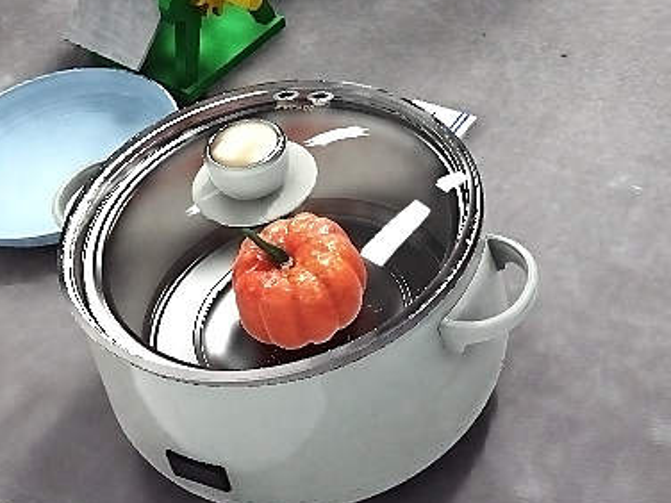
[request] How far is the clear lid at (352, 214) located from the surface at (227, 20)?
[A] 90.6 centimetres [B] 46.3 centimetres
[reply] B
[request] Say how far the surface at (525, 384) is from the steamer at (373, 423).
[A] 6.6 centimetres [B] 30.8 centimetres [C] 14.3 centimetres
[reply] C
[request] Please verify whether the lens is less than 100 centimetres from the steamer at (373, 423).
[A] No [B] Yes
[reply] B
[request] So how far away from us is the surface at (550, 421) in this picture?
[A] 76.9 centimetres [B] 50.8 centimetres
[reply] A
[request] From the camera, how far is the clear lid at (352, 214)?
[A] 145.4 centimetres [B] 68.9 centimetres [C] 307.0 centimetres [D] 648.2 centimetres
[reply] B
